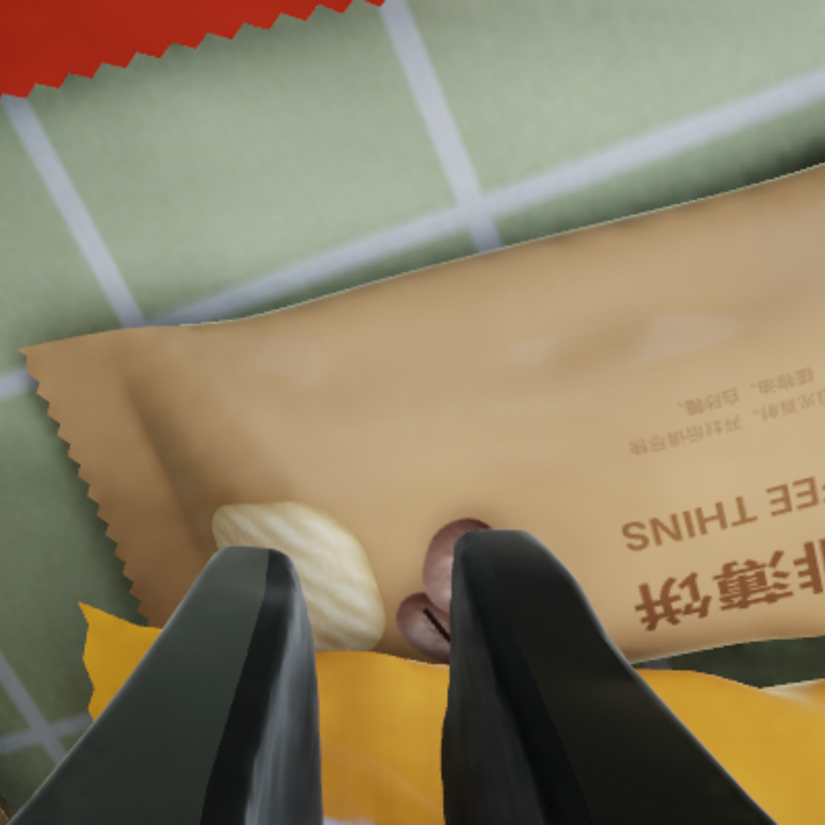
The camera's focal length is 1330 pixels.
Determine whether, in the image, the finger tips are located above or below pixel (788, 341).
below
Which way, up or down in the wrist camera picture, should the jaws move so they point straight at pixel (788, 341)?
up
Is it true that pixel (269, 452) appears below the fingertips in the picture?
no
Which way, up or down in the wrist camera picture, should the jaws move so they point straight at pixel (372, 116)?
up
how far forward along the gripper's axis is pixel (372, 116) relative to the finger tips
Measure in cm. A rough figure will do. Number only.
5
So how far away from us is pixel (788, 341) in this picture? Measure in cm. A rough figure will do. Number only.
12
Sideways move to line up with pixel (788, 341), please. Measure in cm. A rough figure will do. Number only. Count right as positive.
4
